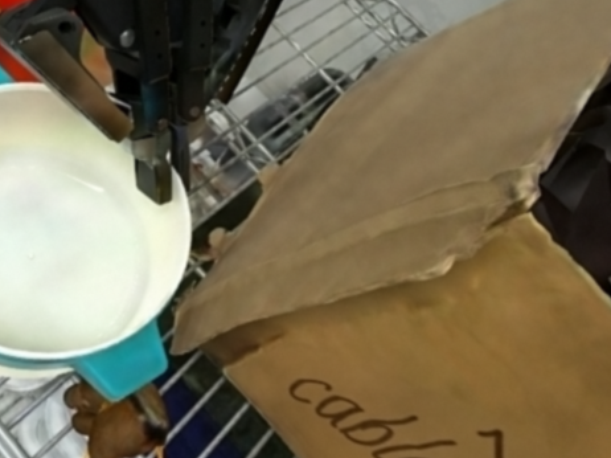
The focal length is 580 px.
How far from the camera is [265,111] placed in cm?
97.2

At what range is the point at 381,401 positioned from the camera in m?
0.27

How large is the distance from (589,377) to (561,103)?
9.7 centimetres

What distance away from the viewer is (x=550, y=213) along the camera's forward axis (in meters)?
0.28

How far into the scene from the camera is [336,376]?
275mm

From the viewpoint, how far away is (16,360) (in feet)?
0.64

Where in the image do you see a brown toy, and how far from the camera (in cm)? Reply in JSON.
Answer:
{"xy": [132, 418], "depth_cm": 26.6}

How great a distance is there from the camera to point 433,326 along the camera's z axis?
0.743ft

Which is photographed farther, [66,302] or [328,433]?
[328,433]

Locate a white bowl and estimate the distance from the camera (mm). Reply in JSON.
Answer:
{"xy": [48, 240], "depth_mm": 273}

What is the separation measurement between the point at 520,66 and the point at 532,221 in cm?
15.6

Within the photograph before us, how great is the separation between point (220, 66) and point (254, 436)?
1.832ft

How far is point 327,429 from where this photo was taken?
306 mm

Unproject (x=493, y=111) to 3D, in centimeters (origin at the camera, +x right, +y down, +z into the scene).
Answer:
(7.7, -5.1, 27.2)

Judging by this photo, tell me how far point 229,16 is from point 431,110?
0.409ft

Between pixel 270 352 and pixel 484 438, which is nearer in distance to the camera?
pixel 484 438

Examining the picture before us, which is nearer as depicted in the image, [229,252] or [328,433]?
[328,433]

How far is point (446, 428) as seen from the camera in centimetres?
25.5

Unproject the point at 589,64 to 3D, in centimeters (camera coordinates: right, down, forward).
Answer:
(11.0, -6.8, 26.3)
